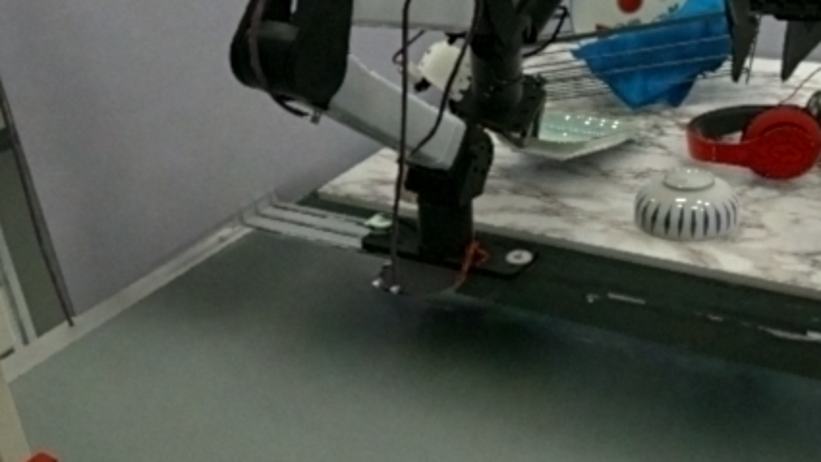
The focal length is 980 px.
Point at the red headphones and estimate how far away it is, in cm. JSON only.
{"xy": [764, 149], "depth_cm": 115.2}
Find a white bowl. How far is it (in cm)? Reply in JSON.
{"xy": [692, 215], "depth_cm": 106.3}
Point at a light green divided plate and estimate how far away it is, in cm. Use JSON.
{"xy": [594, 132], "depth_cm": 131.2}
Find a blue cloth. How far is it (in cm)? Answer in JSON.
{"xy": [636, 86], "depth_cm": 141.9}
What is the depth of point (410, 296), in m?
1.034
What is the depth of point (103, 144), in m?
1.066
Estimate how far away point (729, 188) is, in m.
1.089
